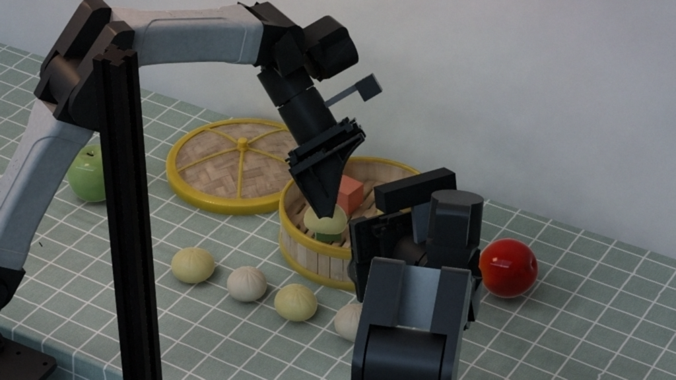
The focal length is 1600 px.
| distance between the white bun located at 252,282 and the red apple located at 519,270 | 34 cm |
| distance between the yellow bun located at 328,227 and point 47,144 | 37 cm |
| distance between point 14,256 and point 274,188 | 47 cm |
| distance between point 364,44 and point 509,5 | 24 cm |
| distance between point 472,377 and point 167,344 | 38 cm |
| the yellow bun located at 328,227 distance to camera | 198 cm |
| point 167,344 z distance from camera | 199 cm |
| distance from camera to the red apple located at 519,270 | 201 cm |
